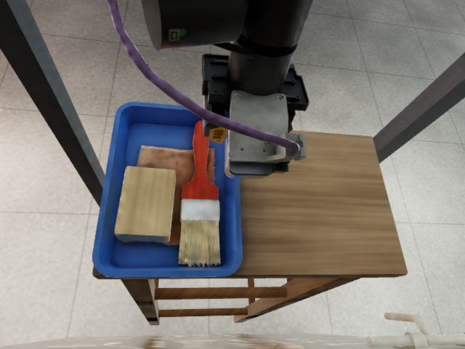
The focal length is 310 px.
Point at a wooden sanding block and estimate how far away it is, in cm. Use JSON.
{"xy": [149, 201], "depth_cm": 37.0}
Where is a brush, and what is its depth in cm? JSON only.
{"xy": [202, 206], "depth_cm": 39.5}
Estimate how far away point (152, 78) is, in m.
0.19
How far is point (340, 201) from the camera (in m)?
0.46
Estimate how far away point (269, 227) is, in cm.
42.5
